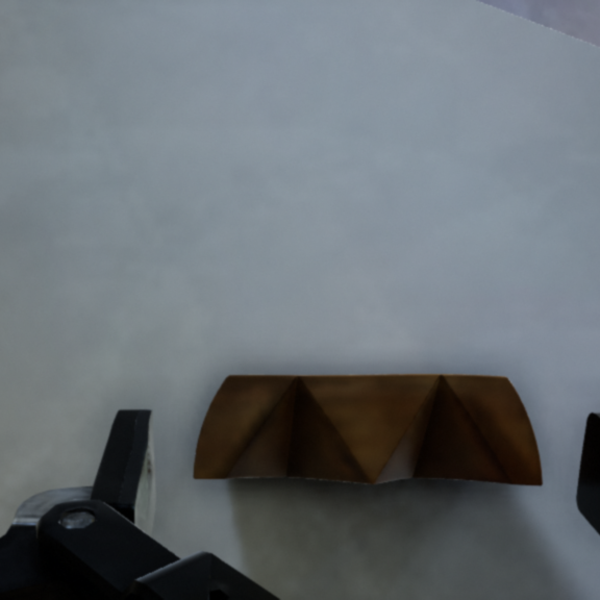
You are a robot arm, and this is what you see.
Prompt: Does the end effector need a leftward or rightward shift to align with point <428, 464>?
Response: right

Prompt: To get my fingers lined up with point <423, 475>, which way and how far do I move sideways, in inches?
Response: 0.7in right

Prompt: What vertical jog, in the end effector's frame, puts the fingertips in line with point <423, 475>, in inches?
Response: 0.6in down

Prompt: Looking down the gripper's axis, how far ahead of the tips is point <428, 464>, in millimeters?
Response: 6mm

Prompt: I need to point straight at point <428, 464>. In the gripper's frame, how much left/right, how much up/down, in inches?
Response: 0.7in right; 0.5in down

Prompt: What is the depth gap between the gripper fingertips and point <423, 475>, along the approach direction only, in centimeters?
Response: 0.8cm

